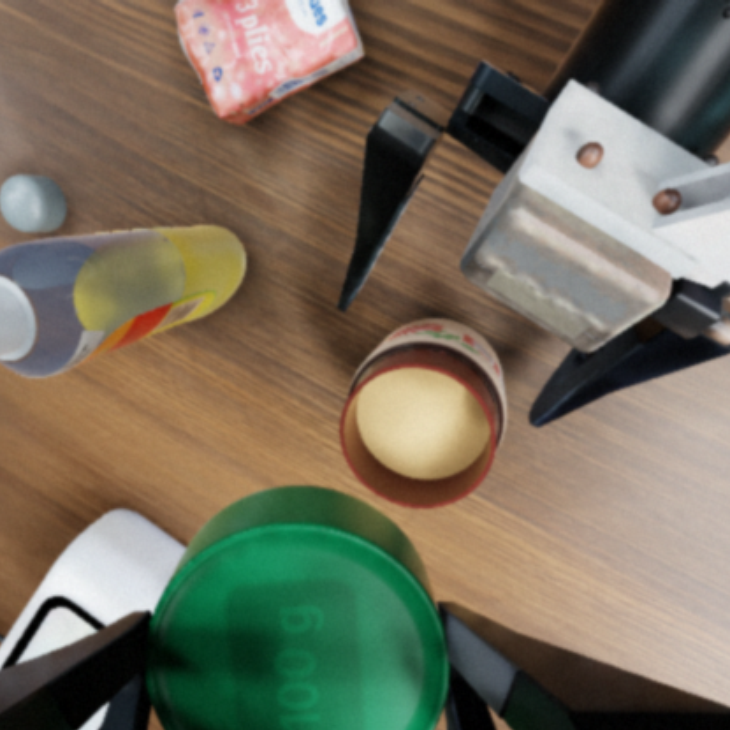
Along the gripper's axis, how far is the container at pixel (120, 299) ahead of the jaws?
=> 7.6 cm
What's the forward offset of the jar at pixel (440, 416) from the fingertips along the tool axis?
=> 10.4 cm
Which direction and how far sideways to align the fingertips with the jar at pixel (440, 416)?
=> 5.6 cm to the right
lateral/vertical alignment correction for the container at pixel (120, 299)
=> 6.4 cm to the left, 7.7 cm up
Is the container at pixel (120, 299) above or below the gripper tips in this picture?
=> above
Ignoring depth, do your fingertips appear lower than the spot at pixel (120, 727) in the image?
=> no
